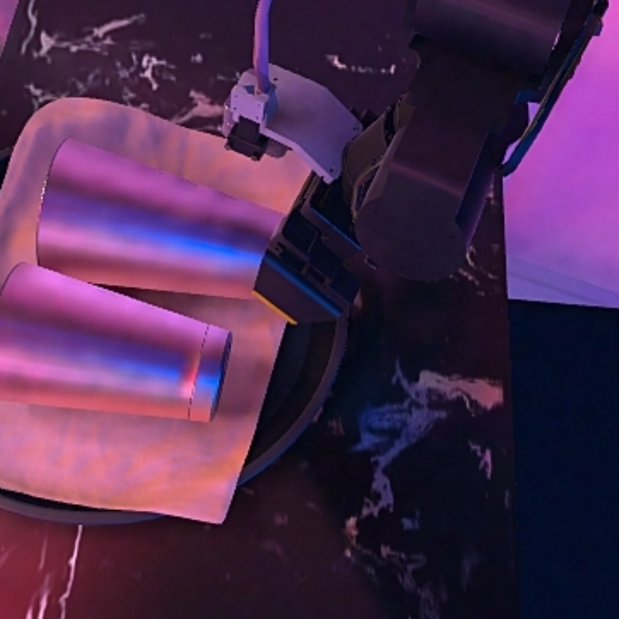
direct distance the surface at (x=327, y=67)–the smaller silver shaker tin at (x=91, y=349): 14.5 inches.
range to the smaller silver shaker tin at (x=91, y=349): 20.9 inches.
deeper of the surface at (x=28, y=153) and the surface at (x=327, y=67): The surface at (x=327, y=67).
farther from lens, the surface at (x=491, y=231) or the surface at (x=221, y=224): The surface at (x=491, y=231).
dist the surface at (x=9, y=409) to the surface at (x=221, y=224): 7.2 inches.
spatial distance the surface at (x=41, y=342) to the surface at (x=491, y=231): 13.9 inches.
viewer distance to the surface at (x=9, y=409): 23.0 inches.
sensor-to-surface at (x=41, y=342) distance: 20.7 inches.
